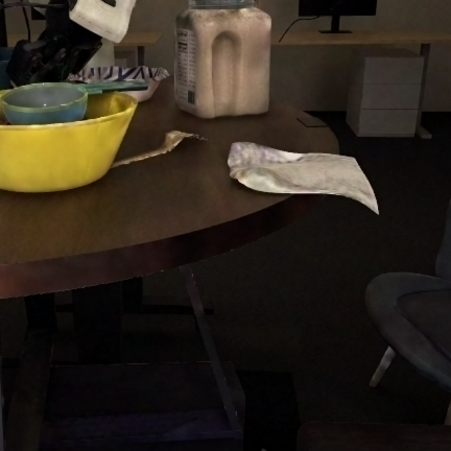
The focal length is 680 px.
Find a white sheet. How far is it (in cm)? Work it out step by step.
Pixel: (259, 163)
Edge pixels: (228, 158), (371, 187)
Apparent span = √((371 − 228)² + (187 − 158)²) = 146 px
Actual span ≈ 13.3 cm
Depth = focal length × actual span / apparent span = 680 × 13.3 / 146 = 61.9 cm
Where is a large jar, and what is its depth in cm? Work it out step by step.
Pixel: (209, 34)
Edge pixels: (174, 59), (270, 59)
Apparent span = 270 − 174 = 96 px
Actual span ≈ 12.3 cm
Depth = focal length × actual span / apparent span = 680 × 12.3 / 96 = 87.1 cm
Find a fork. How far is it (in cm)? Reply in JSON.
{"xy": [165, 146], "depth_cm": 71.3}
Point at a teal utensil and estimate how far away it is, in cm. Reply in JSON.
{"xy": [34, 98], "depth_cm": 67.8}
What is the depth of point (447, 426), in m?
1.369
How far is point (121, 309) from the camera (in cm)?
166.4
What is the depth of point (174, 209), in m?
0.542
